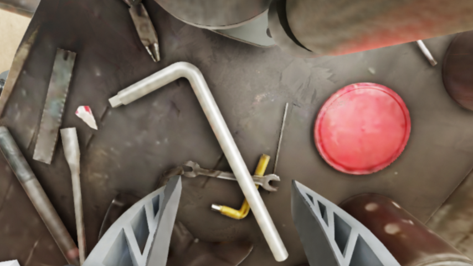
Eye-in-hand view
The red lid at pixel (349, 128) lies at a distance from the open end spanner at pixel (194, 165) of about 7.5 inches.
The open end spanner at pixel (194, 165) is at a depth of 14.8 inches.
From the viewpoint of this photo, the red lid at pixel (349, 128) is 14.0 inches away.
